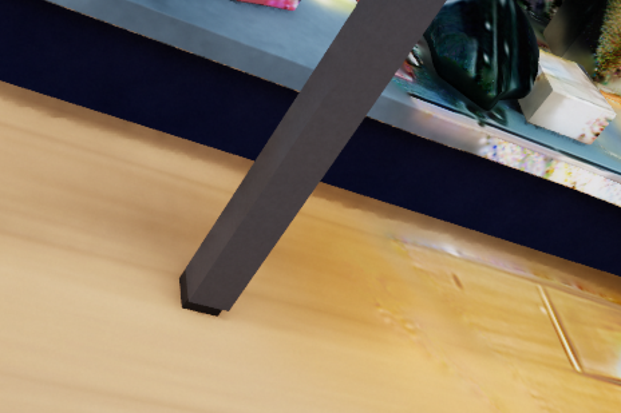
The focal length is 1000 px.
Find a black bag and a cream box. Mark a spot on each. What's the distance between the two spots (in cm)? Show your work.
Black bag: at (490, 34), depth ≈ 116.3 cm
Cream box: at (572, 95), depth ≈ 120.0 cm
Gap in the image plane ≈ 12.7 cm
Depth gap = 120.0 − 116.3 = 3.7 cm
Total distance = √(gap in the image plane² + depth gap²) = √(12.7² + 3.7²) = 13.2 cm
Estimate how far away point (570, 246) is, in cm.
137.3
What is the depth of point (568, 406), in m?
1.124
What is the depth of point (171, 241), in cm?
100.1
